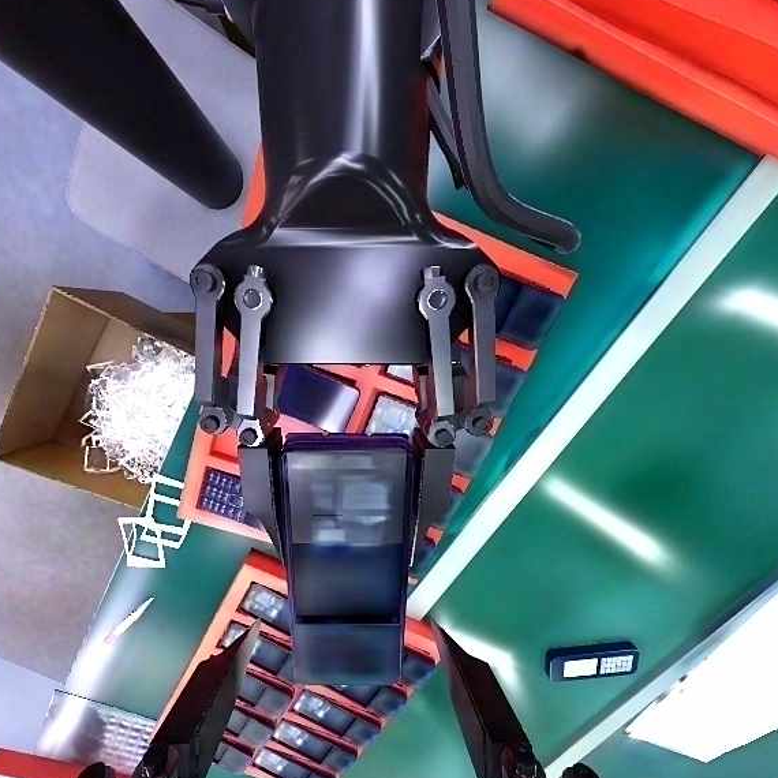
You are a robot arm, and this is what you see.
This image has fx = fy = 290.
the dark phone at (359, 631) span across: 5.2 centimeters
